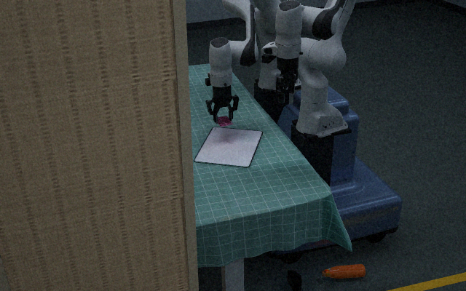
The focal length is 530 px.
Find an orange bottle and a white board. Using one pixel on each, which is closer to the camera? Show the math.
Orange bottle: pixel (338, 271), depth ≈ 250.8 cm
White board: pixel (226, 142), depth ≈ 218.8 cm
Compare the depths: 218.8 < 250.8
Closer: white board
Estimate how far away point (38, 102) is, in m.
1.10
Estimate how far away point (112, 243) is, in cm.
133.5
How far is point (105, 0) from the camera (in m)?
1.04
